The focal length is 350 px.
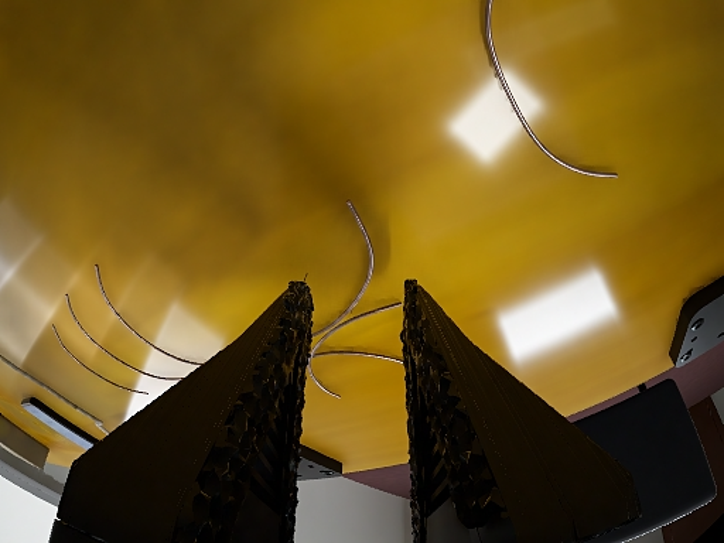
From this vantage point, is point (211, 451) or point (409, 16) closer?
point (211, 451)

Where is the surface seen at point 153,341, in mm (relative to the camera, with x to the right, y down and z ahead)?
(-106, 35, 151)

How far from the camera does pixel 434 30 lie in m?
0.067

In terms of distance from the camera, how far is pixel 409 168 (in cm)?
9.2

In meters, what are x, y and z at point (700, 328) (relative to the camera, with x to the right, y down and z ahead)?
(0.193, 0.033, 0.128)

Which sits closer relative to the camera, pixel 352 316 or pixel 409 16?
pixel 409 16

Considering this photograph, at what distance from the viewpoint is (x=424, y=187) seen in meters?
0.096

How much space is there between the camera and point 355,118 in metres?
0.083

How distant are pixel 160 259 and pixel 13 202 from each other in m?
0.084

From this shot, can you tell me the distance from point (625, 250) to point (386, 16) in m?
0.118

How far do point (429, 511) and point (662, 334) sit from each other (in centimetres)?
17.8

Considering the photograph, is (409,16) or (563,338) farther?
(563,338)

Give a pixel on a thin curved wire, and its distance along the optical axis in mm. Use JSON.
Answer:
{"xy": [581, 171], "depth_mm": 86}

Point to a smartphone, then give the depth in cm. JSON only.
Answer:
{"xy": [33, 406], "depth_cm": 24.9}

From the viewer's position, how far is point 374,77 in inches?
2.97

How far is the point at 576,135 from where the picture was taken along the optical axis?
8.1 centimetres

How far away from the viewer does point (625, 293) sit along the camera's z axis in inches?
4.85

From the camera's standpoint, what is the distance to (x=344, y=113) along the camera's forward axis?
0.269ft

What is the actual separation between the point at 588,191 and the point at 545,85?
3.9 cm
